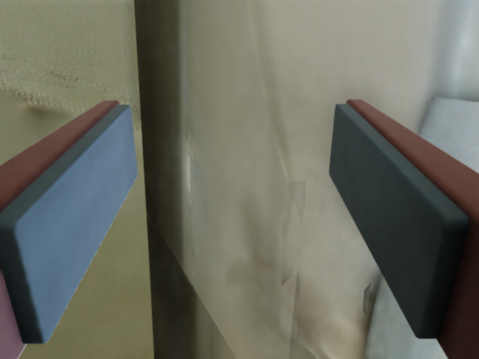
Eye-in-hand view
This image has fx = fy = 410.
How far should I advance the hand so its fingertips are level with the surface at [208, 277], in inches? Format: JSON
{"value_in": 4.8}
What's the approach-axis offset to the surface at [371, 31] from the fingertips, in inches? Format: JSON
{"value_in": 0.9}
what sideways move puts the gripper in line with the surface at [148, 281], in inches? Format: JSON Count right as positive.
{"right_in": -2.3}
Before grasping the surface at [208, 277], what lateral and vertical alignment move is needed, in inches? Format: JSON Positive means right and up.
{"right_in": -0.7, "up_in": -5.4}
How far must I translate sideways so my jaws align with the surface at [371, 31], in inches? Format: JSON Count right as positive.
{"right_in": 1.6}
